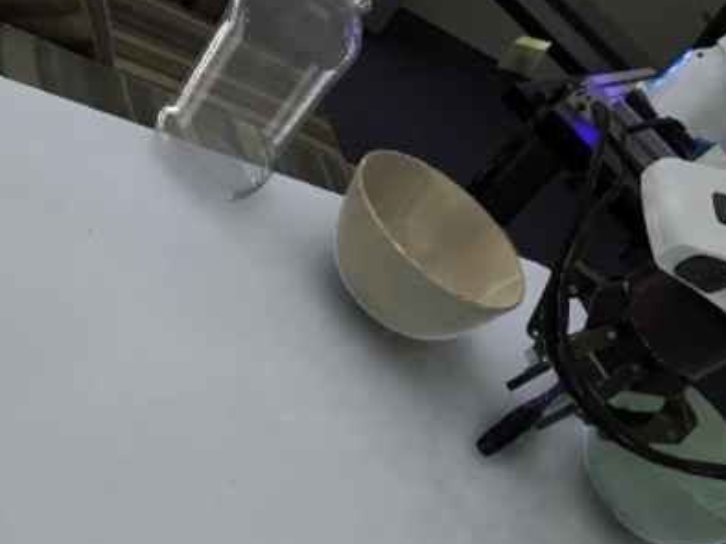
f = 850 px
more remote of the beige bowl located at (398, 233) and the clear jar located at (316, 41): beige bowl
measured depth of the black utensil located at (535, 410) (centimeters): 62.6
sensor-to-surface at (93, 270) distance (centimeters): 47.0
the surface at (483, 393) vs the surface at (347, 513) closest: surface at (347, 513)
